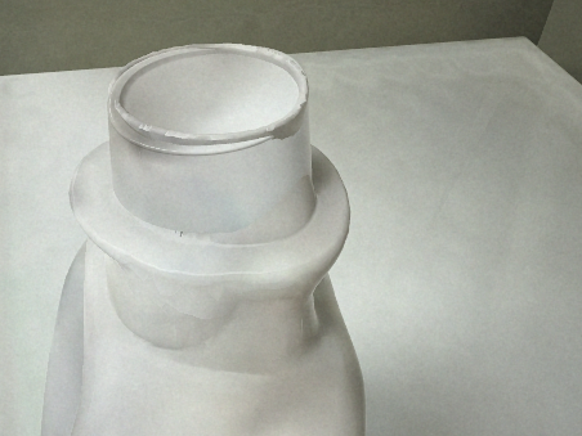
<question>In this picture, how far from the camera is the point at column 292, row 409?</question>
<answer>about 156 mm</answer>
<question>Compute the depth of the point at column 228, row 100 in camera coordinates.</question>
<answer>about 158 mm</answer>
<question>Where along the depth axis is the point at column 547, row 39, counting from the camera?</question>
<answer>about 1037 mm</answer>
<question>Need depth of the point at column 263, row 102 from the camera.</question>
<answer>about 154 mm</answer>
